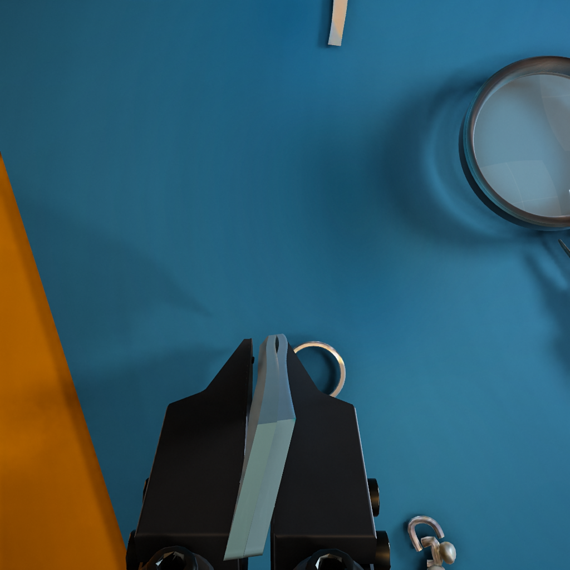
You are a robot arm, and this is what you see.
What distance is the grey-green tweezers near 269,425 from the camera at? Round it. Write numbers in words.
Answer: Four centimetres.
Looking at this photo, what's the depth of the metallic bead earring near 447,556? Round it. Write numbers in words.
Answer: Sixteen centimetres.
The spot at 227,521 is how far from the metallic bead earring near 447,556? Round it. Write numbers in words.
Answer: Eleven centimetres.
